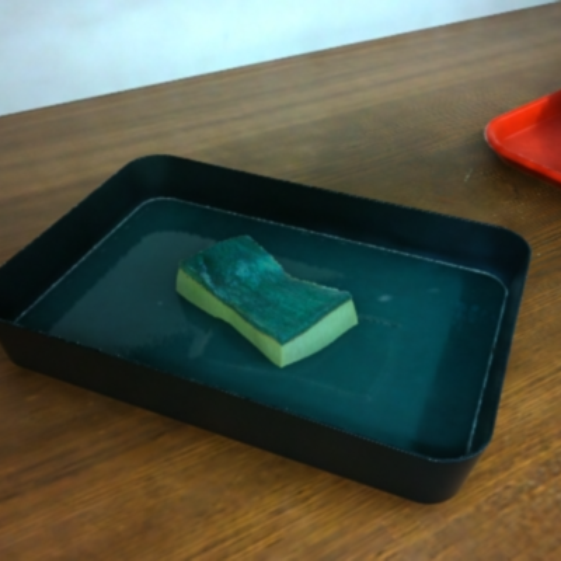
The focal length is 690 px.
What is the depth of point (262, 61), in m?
0.733
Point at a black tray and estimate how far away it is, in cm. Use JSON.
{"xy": [338, 413], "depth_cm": 33.7}
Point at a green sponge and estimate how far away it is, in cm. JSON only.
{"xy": [282, 313], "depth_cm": 36.6}
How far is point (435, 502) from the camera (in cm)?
30.5
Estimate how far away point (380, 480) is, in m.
0.305
